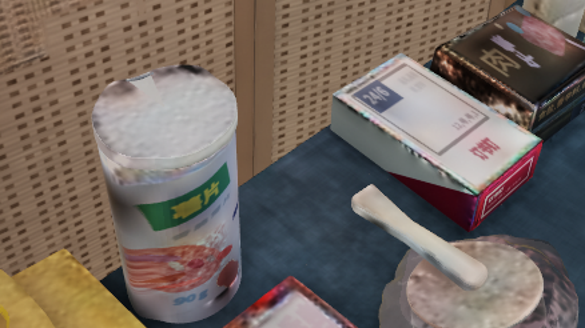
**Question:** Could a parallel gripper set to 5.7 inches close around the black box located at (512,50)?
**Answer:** Yes

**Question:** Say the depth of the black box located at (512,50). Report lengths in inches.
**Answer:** Along the camera's viewing axis, the black box located at (512,50) is 20.7 inches out.

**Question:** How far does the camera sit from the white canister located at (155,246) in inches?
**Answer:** Measured from the camera, the white canister located at (155,246) is 14.1 inches away.

